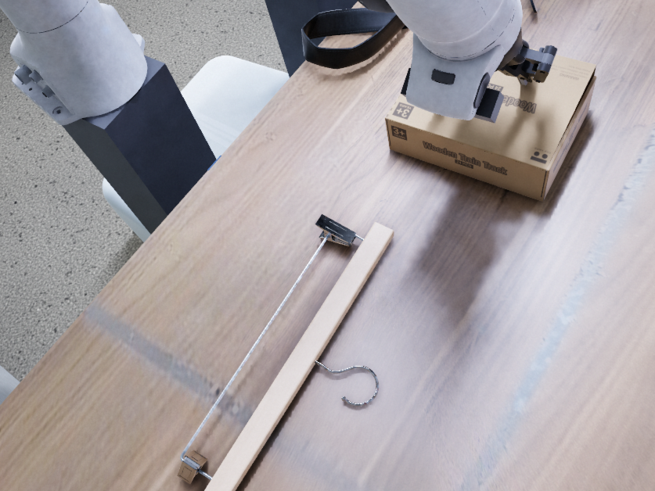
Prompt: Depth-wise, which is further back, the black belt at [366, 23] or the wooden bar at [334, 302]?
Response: The black belt, I'd say.

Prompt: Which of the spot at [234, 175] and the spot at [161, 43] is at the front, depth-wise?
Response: I'd say the spot at [234, 175].

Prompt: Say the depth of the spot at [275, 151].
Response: Somewhere near 83.8 centimeters.

